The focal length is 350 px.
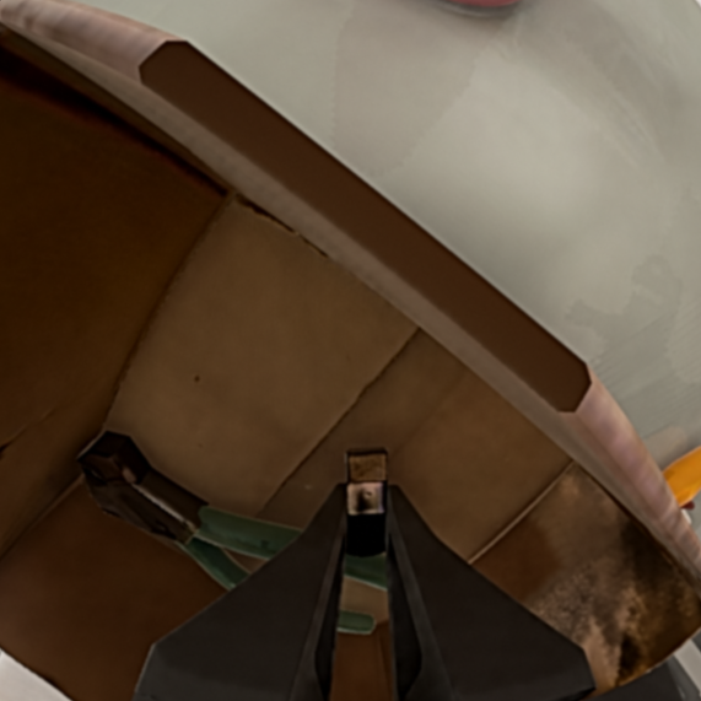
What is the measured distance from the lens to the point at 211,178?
0.225 feet

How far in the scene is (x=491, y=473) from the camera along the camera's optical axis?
0.376 feet

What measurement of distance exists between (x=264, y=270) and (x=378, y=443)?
0.062m

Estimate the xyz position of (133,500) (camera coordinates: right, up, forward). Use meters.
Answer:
(-0.070, -0.047, 0.090)

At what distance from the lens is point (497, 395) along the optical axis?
106 millimetres

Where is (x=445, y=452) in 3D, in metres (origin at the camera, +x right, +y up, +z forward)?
(0.031, -0.034, 0.110)

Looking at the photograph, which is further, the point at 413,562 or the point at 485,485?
the point at 485,485

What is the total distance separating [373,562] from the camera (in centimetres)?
10.5

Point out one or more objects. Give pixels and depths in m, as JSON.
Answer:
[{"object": "green handled cutters", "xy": [120, 495], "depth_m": 0.089}]

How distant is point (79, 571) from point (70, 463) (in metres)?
0.038

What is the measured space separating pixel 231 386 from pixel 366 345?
0.040 meters

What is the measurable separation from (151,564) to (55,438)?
0.215 feet

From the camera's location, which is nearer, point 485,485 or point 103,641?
point 103,641

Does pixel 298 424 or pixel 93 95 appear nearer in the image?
pixel 93 95

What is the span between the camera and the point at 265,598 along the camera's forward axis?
0.141 ft

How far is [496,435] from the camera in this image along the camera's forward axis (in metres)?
0.110

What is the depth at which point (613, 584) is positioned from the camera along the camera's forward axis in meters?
0.068

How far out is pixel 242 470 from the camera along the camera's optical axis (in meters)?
0.103
